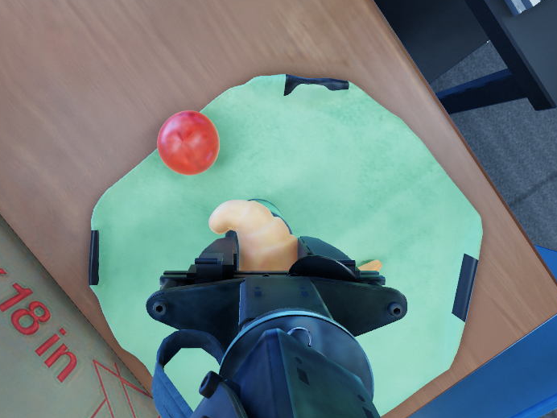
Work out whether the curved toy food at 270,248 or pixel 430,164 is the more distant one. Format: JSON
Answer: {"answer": "pixel 430,164"}
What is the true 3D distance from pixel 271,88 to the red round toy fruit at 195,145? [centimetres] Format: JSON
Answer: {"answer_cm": 8.0}
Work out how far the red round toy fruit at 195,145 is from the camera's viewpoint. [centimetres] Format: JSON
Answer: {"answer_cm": 21.7}
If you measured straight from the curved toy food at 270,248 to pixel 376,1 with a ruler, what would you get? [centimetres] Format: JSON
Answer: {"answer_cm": 82.0}
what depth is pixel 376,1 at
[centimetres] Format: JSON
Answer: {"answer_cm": 78.5}
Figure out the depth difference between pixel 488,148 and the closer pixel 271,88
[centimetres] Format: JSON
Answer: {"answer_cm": 76.6}
